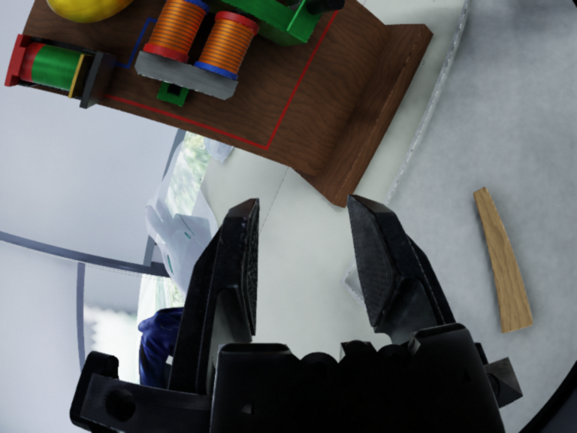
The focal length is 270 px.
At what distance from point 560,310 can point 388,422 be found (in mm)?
140

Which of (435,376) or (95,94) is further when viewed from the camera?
(95,94)

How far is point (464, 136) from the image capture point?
148mm

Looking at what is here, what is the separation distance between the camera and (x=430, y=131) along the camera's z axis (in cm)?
17.2

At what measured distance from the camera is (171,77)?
133mm

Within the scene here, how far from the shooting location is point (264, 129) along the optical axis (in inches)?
8.24

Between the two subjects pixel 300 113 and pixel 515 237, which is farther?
pixel 300 113

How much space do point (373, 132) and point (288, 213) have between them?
0.468 ft

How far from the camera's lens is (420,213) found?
169 mm

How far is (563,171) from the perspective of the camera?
0.090 metres

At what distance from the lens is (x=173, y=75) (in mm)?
133

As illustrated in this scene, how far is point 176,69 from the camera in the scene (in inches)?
5.20

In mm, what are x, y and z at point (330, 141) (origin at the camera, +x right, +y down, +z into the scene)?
(39, -68, 239)

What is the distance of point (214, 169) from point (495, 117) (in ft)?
1.899

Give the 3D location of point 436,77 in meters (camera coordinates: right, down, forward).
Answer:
(0.119, -0.111, 0.176)

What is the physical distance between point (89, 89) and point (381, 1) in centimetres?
32.2

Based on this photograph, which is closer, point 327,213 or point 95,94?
point 95,94
